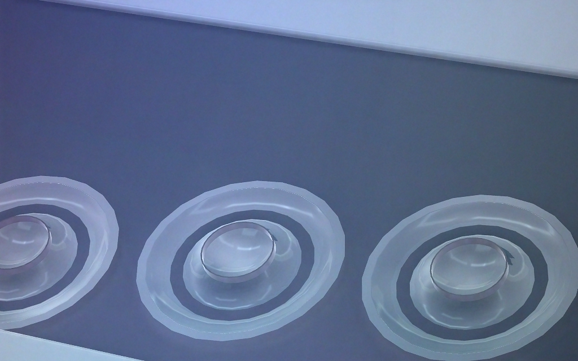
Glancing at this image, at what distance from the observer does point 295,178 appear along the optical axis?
609 mm

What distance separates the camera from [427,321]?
56.5cm

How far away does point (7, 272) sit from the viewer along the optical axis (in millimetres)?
600

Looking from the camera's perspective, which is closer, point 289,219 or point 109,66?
point 289,219

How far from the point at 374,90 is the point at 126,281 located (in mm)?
89

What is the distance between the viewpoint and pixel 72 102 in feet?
2.129

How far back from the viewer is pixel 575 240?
1.883ft

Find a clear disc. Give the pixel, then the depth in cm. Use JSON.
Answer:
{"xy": [476, 212], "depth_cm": 58.6}

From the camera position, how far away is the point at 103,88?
0.650 m

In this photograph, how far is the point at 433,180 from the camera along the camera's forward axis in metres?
0.598

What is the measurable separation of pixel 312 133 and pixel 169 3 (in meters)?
0.074

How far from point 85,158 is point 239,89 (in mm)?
47

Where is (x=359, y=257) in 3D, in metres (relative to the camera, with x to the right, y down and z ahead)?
(0.018, 0.020, 0.585)

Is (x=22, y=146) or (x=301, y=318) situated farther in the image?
(x=22, y=146)

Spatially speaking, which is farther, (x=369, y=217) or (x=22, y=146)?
(x=22, y=146)

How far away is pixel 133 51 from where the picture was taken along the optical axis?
65.9 centimetres

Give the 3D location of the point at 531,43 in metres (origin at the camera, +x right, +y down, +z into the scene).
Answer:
(0.066, -0.038, 0.624)

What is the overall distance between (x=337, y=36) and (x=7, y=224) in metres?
0.108
